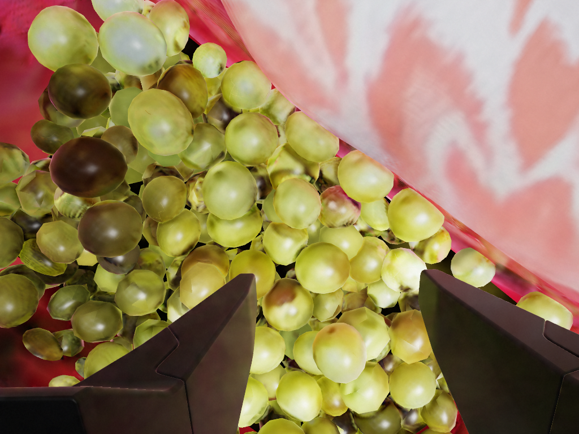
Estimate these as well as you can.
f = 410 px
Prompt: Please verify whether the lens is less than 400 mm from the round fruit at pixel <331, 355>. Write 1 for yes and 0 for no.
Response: 1

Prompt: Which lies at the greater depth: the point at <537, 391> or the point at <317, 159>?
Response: Looks like the point at <317, 159>.

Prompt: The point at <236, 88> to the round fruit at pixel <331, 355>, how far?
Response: Best guess: 158 mm.

